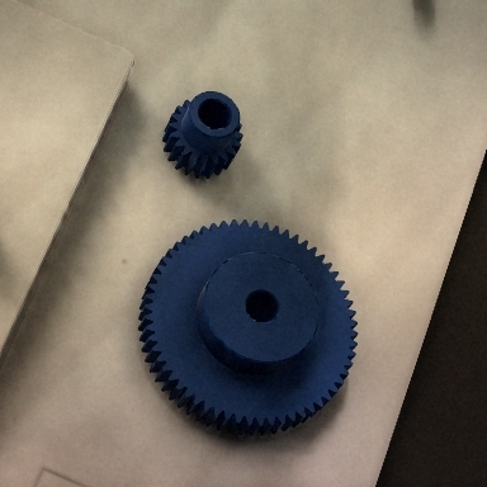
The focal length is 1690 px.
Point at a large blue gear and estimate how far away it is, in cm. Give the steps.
Pixel: (242, 358)
Opposite edges: (168, 249), (324, 405)
Apparent span = √((324 - 168)² + (405 - 249)²) = 221 px
Actual span ≈ 6.2 cm
Depth = focal length × actual span / apparent span = 1690 × 6.2 / 221 = 47.4 cm
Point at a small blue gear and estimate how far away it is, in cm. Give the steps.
Pixel: (197, 137)
Opposite edges: (185, 167), (226, 95)
Apparent span = √((226 - 185)² + (167 - 95)²) = 83 px
Actual span ≈ 2.5 cm
Depth = focal length × actual span / apparent span = 1690 × 2.5 / 83 = 50.9 cm
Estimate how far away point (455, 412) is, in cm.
49.9
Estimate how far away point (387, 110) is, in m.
0.529
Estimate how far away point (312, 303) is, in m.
0.473
